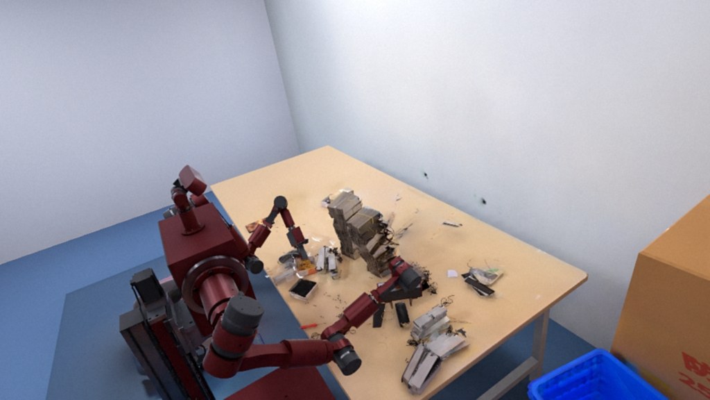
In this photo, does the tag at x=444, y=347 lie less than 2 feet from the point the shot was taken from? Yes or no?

no

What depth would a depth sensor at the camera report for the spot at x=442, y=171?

about 8.8 feet

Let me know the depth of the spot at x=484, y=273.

about 5.3 feet

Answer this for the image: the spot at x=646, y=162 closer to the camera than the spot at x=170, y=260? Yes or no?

no

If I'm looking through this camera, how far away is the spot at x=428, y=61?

about 7.8 feet

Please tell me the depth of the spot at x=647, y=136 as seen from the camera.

about 4.9 feet

